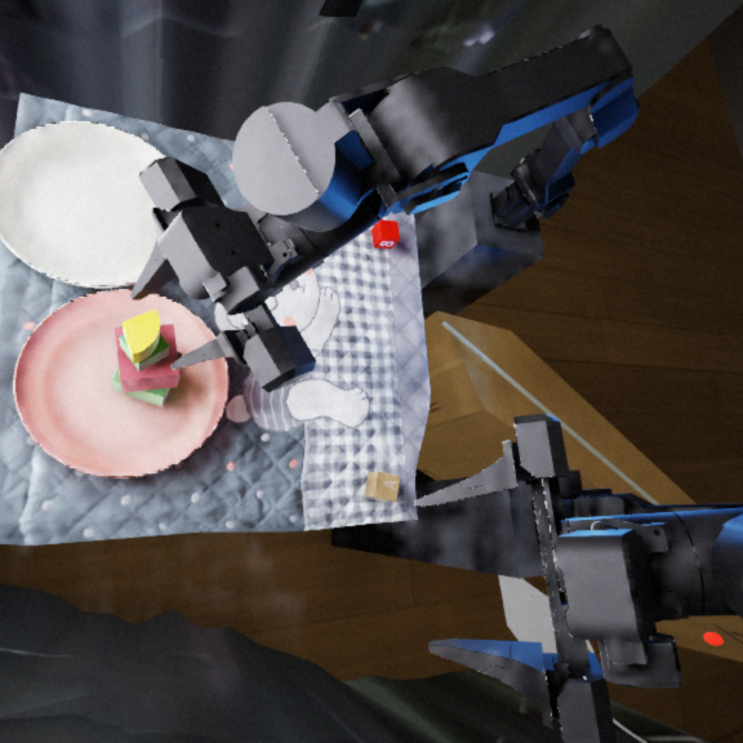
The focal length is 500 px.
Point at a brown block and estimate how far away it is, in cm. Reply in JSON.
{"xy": [390, 484], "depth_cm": 59.2}
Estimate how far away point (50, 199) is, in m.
0.541
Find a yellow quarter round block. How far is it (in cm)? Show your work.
Pixel: (141, 342)
Edges: (138, 316), (150, 353)
Span in the image = √((150 - 138)² + (353 - 316)²) = 39 px
Actual span ≈ 3.3 cm
Distance = focal length × actual span / span in the image = 500 × 3.3 / 39 = 42.3 cm
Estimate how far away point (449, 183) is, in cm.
32.6
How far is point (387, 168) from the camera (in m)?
0.303
